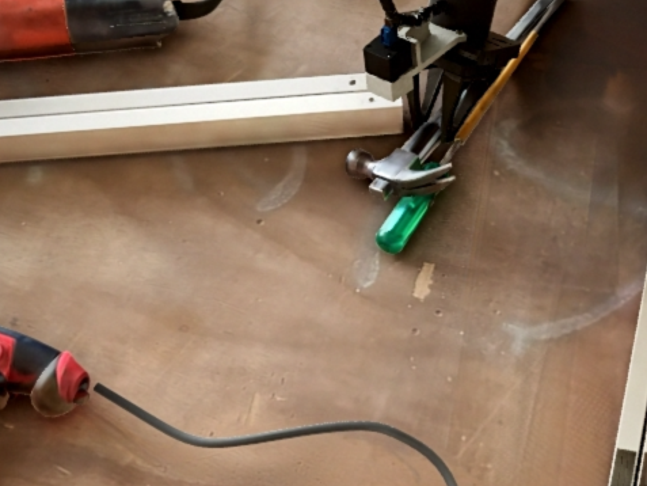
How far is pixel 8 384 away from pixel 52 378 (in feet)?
0.14

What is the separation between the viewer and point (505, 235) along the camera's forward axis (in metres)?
1.39

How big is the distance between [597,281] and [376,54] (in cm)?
27.1

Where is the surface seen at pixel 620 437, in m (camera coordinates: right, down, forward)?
(0.231, 0.152, 1.247)

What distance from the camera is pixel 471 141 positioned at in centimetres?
144.3

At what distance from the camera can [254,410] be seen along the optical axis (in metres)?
1.33

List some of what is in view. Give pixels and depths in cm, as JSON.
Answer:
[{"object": "white metal profile", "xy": [79, 140], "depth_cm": 144.4}, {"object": "grey cord", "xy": [110, 393], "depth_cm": 131.2}, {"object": "long white profile", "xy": [91, 102], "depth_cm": 144.4}]

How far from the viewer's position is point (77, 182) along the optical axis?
145.5cm

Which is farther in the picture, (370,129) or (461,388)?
(370,129)

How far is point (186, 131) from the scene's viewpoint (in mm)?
1437

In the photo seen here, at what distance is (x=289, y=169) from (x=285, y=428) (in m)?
0.25

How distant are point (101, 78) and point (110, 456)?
38.2cm

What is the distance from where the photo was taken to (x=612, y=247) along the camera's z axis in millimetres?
1378

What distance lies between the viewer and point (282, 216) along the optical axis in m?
1.42

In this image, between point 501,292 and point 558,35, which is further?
point 558,35

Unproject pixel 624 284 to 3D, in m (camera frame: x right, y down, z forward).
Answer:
(0.256, 0.035, 1.360)

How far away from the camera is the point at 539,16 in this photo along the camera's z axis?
4.882 ft
